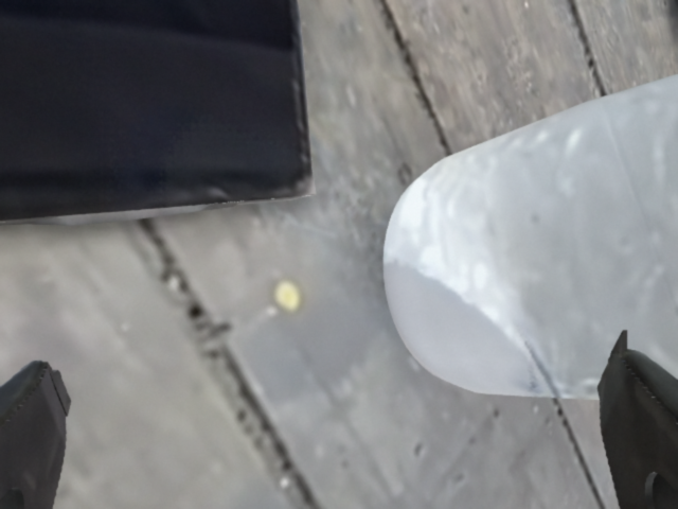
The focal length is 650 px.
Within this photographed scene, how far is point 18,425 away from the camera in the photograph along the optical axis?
93 millimetres

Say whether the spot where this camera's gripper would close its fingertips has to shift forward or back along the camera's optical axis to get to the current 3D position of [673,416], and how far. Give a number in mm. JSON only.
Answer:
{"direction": "back", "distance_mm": 21}

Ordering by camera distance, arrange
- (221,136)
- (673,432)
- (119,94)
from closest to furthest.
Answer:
(673,432) < (119,94) < (221,136)

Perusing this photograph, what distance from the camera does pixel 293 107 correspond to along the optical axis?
0.723ft

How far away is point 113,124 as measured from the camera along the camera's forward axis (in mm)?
180

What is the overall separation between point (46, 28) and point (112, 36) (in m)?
0.017

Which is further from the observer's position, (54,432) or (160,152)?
(160,152)

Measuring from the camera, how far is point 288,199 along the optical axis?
222 mm

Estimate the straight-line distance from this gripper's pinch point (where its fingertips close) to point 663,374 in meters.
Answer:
0.051

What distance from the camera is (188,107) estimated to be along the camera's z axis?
19.4cm

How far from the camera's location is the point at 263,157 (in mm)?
213

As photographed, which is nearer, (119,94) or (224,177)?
(119,94)

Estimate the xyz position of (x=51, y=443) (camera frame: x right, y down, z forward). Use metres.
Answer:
(-0.046, 0.031, 0.104)

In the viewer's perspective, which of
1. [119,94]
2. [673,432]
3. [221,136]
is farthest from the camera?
[221,136]

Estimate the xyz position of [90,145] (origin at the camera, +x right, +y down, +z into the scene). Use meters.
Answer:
(-0.068, -0.030, 0.176)

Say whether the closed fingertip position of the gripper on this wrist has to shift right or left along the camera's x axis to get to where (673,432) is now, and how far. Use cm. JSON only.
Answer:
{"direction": "right", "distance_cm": 4.6}

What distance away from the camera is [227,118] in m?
0.203

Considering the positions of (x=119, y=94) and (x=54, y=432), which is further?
(x=119, y=94)

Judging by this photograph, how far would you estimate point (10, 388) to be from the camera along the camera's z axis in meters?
0.097

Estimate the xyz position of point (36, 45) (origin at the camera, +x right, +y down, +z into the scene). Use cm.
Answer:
(-7.8, -5.4, 16.7)

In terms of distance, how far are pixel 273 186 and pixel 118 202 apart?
0.175 feet

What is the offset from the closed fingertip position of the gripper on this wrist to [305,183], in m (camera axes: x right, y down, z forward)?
(-0.011, -0.046, 0.115)

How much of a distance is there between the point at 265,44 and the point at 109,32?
5.2 cm

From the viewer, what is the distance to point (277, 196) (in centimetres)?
21.7

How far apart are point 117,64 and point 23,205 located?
0.153 ft

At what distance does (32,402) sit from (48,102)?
0.327ft

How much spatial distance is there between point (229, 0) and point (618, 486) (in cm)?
17.2
